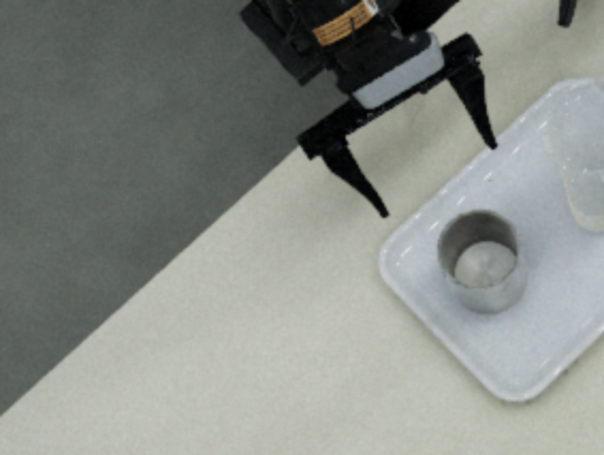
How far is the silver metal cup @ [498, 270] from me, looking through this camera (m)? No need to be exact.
1.4
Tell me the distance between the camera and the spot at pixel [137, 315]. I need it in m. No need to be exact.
1.5
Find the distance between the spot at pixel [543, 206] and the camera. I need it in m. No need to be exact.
1.4
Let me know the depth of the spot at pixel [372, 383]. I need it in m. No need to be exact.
1.4
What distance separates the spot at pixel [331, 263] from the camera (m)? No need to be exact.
1.4
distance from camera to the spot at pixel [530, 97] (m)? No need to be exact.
1.4
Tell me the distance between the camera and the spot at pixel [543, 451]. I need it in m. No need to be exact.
1.3
